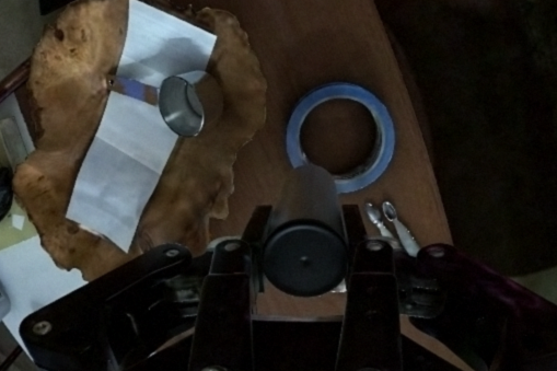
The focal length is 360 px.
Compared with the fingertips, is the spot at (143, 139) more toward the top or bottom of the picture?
top
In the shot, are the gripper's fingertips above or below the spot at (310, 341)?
above
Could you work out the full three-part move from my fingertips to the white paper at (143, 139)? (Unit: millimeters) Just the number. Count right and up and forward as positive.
-157, 7, 162
